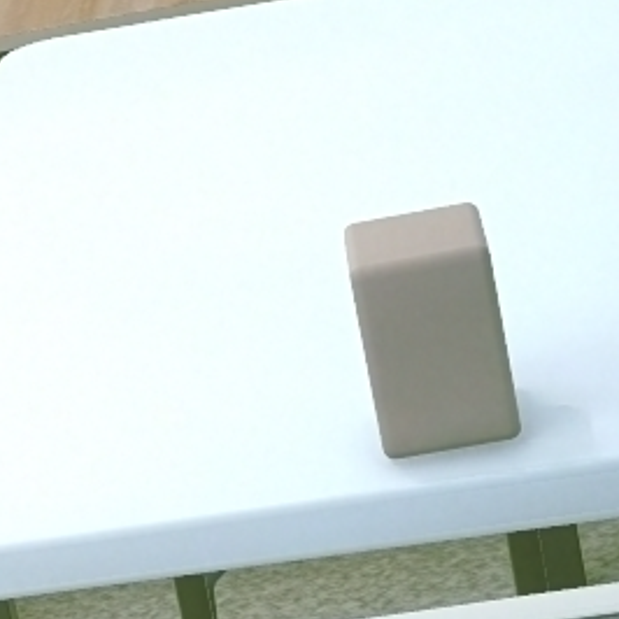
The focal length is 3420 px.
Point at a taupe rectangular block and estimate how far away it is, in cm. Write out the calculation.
Pixel: (415, 285)
Edges: (410, 211), (453, 448)
Span in the image = √((453 - 410)² + (448 - 211)²) = 241 px
Real span ≈ 15.8 cm
Depth = focal length × real span / span in the image = 3420 × 15.8 / 241 = 224.2 cm
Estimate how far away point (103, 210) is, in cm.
283.5
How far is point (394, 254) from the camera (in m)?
2.183
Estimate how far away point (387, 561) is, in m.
3.871
